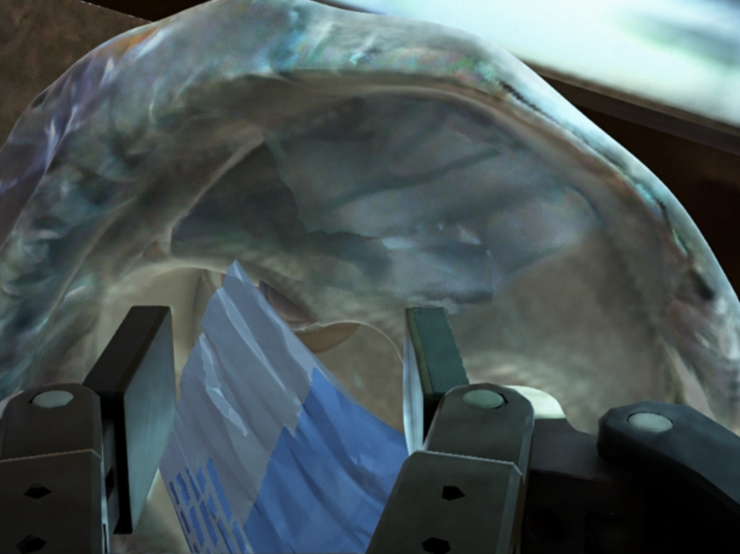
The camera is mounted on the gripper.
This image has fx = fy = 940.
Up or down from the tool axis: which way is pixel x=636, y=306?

In the end effector's frame, the vertical direction toward pixel x=636, y=306 is down.

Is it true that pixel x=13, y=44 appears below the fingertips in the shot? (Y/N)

N.

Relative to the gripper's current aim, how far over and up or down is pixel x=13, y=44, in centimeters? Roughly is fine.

Needs 17 cm to the left and 3 cm up to point at pixel x=13, y=44.

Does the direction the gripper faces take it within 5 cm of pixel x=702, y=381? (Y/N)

N.

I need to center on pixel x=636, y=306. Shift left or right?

Going by the photo, right.

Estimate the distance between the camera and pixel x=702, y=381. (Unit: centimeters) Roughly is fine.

The camera is 28 cm from pixel x=702, y=381.

